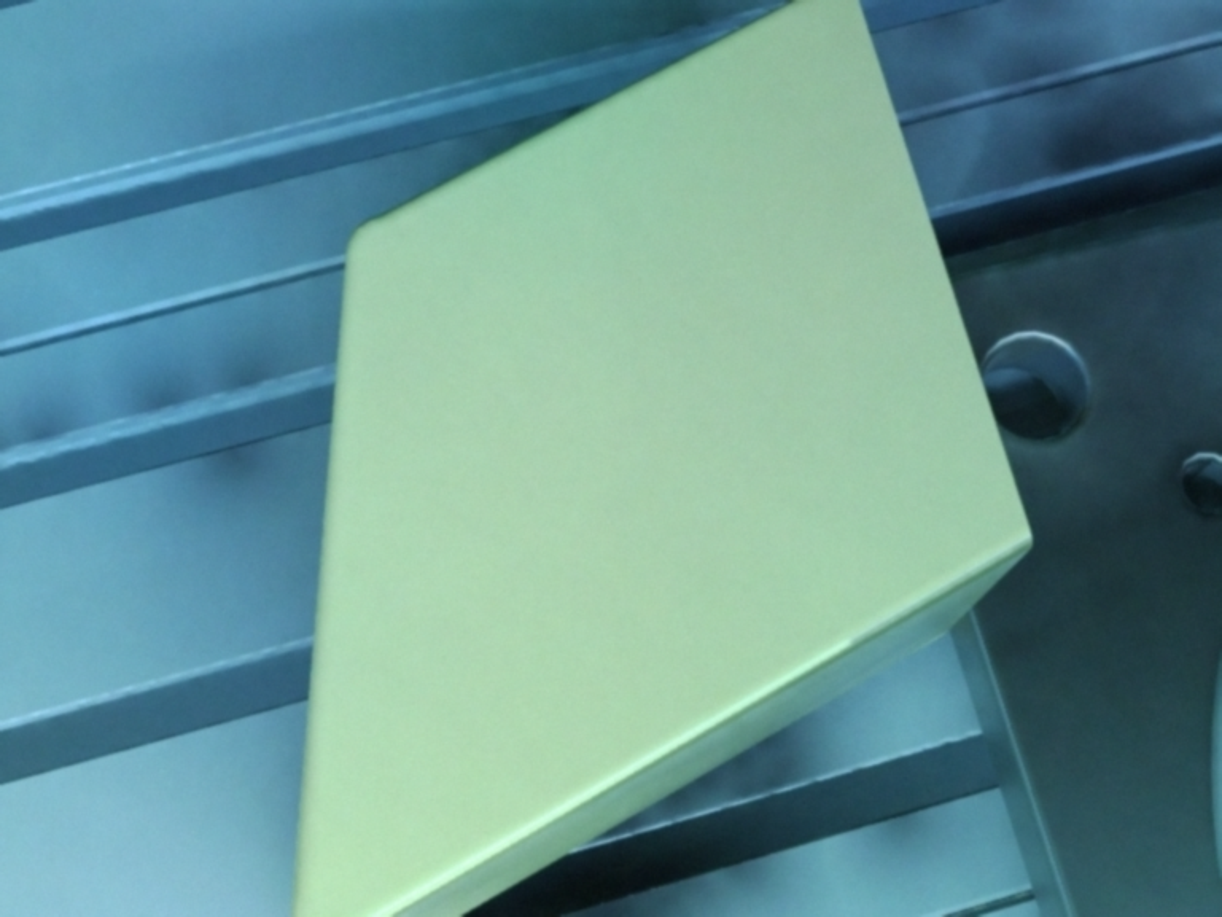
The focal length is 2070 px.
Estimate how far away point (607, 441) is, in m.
0.252
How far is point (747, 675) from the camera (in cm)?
24.5
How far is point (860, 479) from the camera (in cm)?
25.2
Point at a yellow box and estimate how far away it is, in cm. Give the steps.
Location: (688, 440)
Endpoints: (434, 185), (730, 758)
Span in pixels = sqrt((730 - 434)^2 + (758 - 185)^2) = 645 px
True span: about 8.1 cm
Depth = focal length * true span / span in pixels = 2070 * 8.1 / 645 = 26.0 cm
